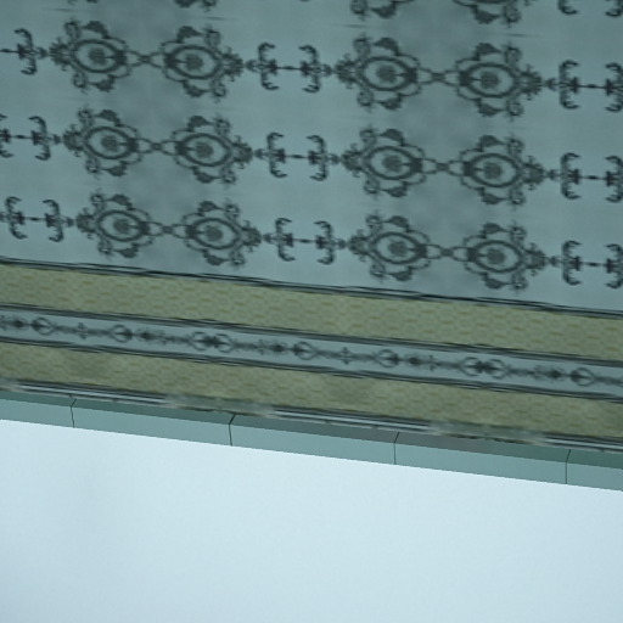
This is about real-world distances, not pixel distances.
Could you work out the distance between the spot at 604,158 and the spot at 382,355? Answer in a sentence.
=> Going straight from the spot at 604,158 to the spot at 382,355 covers 0.61 m.
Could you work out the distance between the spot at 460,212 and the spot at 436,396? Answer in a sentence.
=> Going straight from the spot at 460,212 to the spot at 436,396 covers 0.41 m.
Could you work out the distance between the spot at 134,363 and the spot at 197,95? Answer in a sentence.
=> Going straight from the spot at 134,363 to the spot at 197,95 covers 0.62 m.
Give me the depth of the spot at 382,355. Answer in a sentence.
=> The spot at 382,355 sits 4.16 m from the camera.
